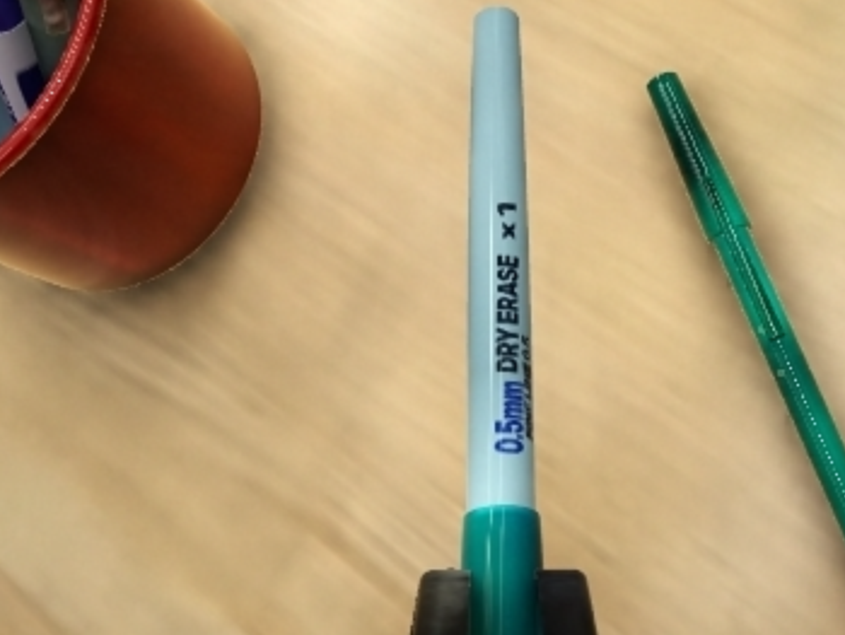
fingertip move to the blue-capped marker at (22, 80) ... left by 0.100 meters, then up by 0.067 meters, then forward by 0.105 meters
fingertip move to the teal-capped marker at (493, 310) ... left by 0.001 meters, then up by 0.040 meters, then forward by 0.024 meters
